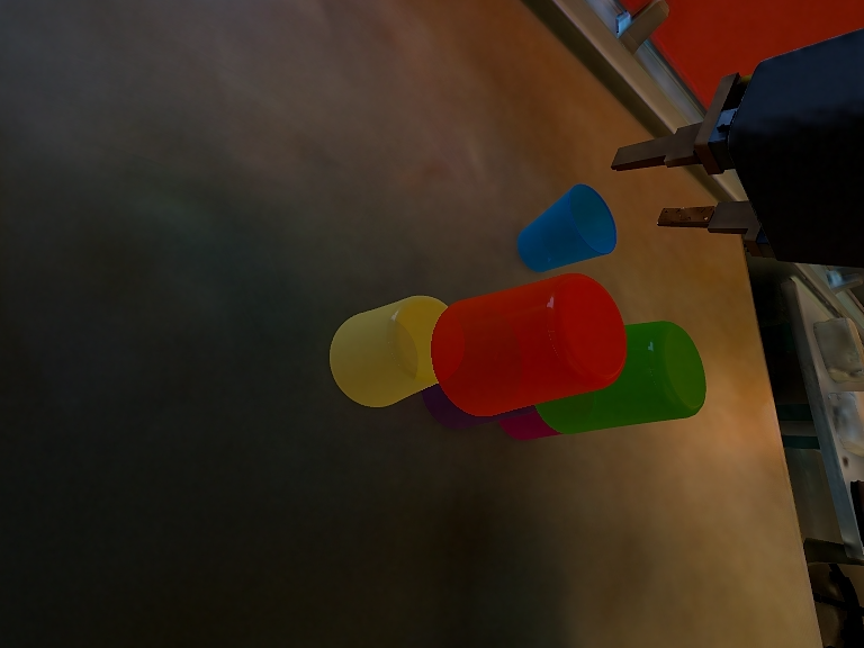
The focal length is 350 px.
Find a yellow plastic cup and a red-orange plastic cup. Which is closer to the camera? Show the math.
Yellow plastic cup: pixel (395, 352), depth ≈ 20.0 cm
Red-orange plastic cup: pixel (586, 340), depth ≈ 15.6 cm
Comparison: 15.6 < 20.0
Closer: red-orange plastic cup
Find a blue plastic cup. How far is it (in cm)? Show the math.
Location: (576, 219)
Edges: (545, 210), (588, 259)
Size in pixels = sqrt((588 - 545)^2 + (259 - 210)^2) = 65 px
True size ≈ 6.9 cm
Distance from the camera = focal length * true size / size in pixels = 350 * 6.9 / 65 = 37.2 cm
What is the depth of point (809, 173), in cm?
15.3
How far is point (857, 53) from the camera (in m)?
0.129
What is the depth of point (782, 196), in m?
0.173
